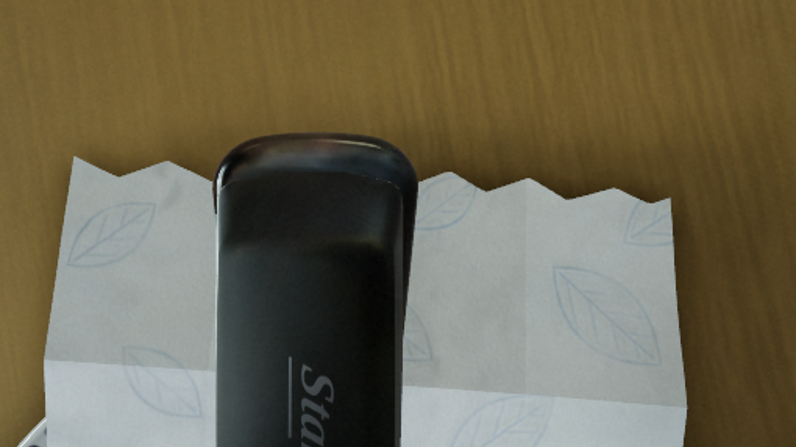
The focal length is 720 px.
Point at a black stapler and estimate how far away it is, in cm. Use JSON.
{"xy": [319, 203], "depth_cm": 12.2}
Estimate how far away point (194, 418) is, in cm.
22.2
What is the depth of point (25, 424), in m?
0.243
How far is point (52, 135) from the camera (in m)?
0.249
